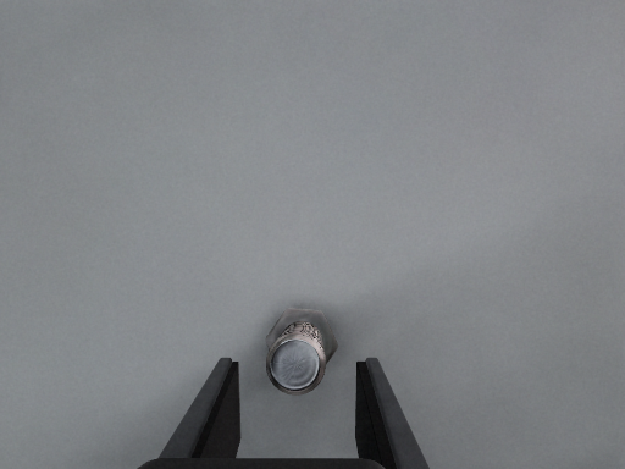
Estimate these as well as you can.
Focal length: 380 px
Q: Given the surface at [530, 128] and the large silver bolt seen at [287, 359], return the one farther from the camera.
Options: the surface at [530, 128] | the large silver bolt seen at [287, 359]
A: the surface at [530, 128]
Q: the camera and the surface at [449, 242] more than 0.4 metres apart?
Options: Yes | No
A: No
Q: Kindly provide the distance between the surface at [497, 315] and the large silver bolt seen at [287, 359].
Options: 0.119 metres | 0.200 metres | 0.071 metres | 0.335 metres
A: 0.119 metres
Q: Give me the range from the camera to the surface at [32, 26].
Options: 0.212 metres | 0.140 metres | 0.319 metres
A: 0.212 metres
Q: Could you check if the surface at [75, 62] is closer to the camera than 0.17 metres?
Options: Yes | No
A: No
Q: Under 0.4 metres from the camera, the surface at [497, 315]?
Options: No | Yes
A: Yes
